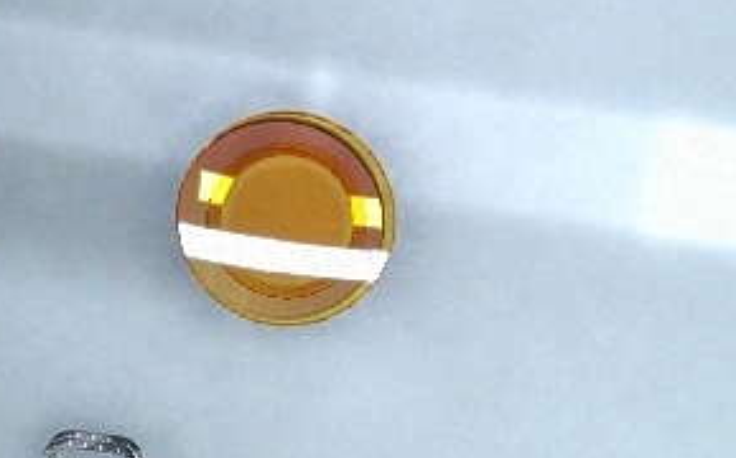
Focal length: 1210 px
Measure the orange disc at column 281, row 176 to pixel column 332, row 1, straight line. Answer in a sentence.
As the crow flies, the orange disc at column 281, row 176 to pixel column 332, row 1 is 0.027 m.
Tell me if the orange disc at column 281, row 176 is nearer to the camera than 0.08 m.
no
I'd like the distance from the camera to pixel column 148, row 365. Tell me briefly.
Pixel column 148, row 365 is at a depth of 0.187 m.
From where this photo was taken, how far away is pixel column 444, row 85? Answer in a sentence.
Relative to the camera, pixel column 444, row 85 sits at a depth of 0.175 m.
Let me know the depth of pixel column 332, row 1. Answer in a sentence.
Seen from the camera, pixel column 332, row 1 lies at a depth of 0.172 m.
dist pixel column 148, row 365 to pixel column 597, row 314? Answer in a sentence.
The real-world distance between pixel column 148, row 365 and pixel column 597, row 314 is approximately 0.070 m.
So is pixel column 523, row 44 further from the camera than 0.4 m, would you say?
no
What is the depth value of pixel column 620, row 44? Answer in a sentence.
In this image, the depth of pixel column 620, row 44 is roughly 0.173 m.
